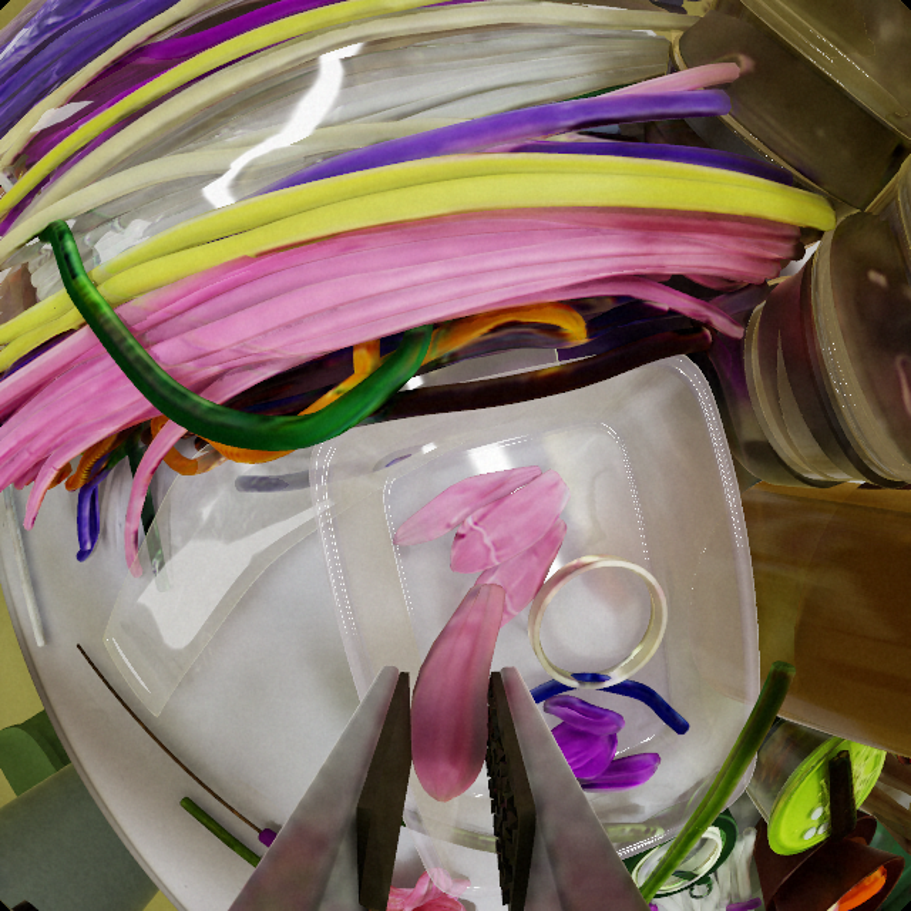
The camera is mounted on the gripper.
I need to move sideways to line up with the tape roll at (659, 622), and the move is 79mm to the right.
Relative to the gripper, the long green stem at (699, 826) is on the right.
The forward offset of the tape roll at (659, 622) from the gripper's fingertips along the gripper's axis is 59mm.
As shown by the wrist cam, the gripper reaches the long green stem at (699, 826) in aim by moving down.
In camera coordinates, the long green stem at (699, 826) has a depth of 91mm.
